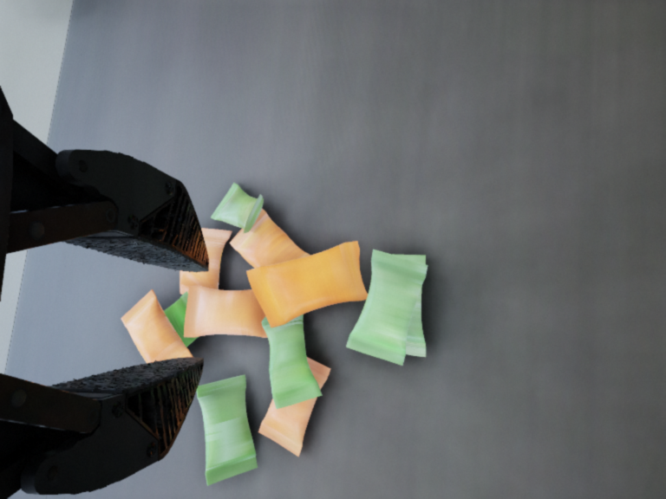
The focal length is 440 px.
Distance from camera to point 312,498: does it exceed 52 centimetres? Write 1 for yes and 0 for no.
0
Distance from camera to the orange candy near 224,320: does it exceed 38 centimetres? Write 1 for yes and 0 for no.
0
Distance from camera to point 300,474: does it exceed 12 centimetres? Write 1 for yes and 0 for no.
1
Distance from camera to the green candy near 235,451: does it exceed 10 centimetres? Write 1 for yes and 0 for no.
1
Distance from camera to point 383,302: does it exceed 47 centimetres? Write 1 for yes and 0 for no.
0
Distance from camera to point 270,417: does it exceed 30 centimetres? Write 1 for yes and 0 for no.
0
Quick sanity check: point 353,42 more than 10 centimetres out from the camera? Write 1 for yes and 0 for no.
1
What is the direct line distance between the green candy near 235,451 and the orange candy near 224,320? [centimeters] Reply in plain English.
I'd say 6.5 centimetres.
